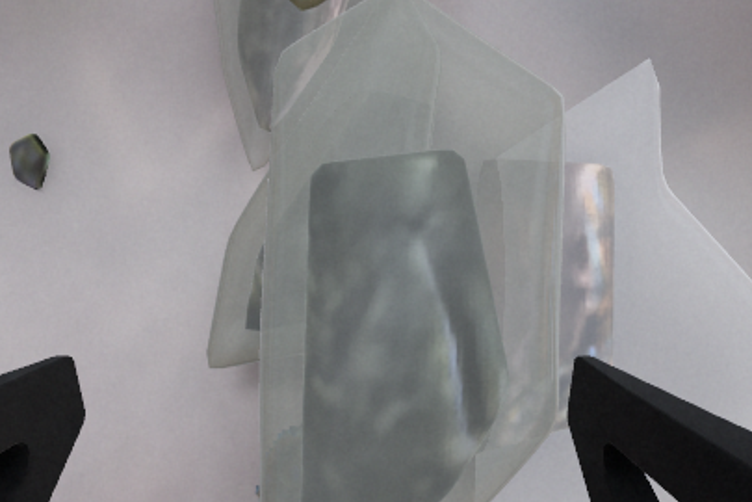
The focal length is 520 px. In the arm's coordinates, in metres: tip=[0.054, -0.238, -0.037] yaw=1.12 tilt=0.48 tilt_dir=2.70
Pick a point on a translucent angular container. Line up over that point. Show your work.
Translucent angular container: at (468, 270)
Spot straight below the gripper: (337, 359)
Error right in the image ≈ 0.031 m
Error up in the image ≈ 0.021 m
Image right, in the arm's axes = (cos(yaw), sin(yaw)) = (cos(1.12), sin(1.12)) = (0.436, 0.900)
Image up, in the arm's axes = (-sin(yaw), cos(yaw)) = (-0.900, 0.436)
Move = error right · image right + error up · image up = 0.031 · (0.436, 0.900) + 0.021 · (-0.900, 0.436) = (-0.005, 0.037) m
Target = tip + move = (0.054, -0.238) + (-0.005, 0.037) = (0.049, -0.201) m
Distance to move = √((-0.005)² + 0.037²) = 0.037 m
Lined up before the move (within 0.02 m)? 0.037 ≥ 0.02, so no
